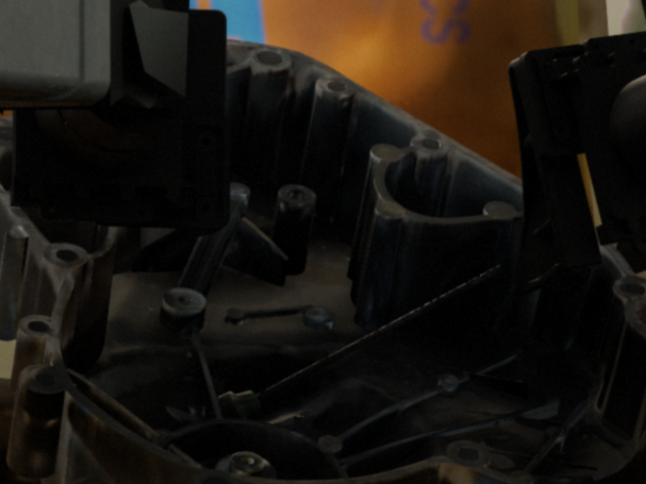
What's the z-distance of pixel x=44, y=46 from the camera? about 1.51 meters
Tell me how far it is between pixel x=44, y=46 and pixel x=54, y=40. about 0.01 meters
how far away is pixel x=54, y=40 from the camera in this shot about 1.52 meters
Under 5 meters from the camera, pixel x=512, y=16? yes
From the camera, how far is pixel x=440, y=122? about 2.32 meters
